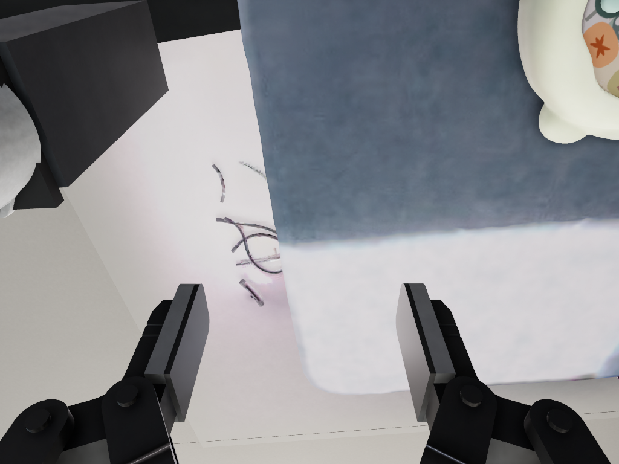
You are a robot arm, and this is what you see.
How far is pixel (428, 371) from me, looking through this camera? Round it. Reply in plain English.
In this image, the depth of pixel (428, 371) is roughly 4 inches.
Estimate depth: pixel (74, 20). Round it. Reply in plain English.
Pixel (74, 20) lies at roughly 19 inches from the camera.
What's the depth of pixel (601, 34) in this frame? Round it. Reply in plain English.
The estimated depth of pixel (601, 34) from the camera is 12 inches.
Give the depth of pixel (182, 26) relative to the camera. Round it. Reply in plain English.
Seen from the camera, pixel (182, 26) lies at a depth of 34 inches.
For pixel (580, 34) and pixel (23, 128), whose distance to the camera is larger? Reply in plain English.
Of pixel (580, 34) and pixel (23, 128), the more distant from the viewpoint is pixel (23, 128).
